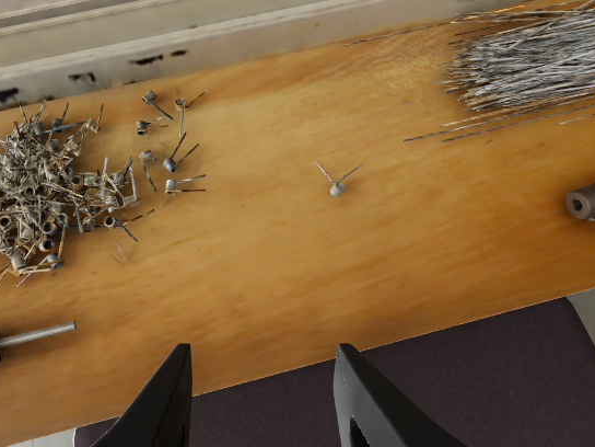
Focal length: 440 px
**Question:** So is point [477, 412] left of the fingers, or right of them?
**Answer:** Right.

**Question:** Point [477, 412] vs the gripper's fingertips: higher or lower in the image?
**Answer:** Lower.

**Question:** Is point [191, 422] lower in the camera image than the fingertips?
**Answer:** Yes.

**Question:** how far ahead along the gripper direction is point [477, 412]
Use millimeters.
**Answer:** Roughly 138 mm.

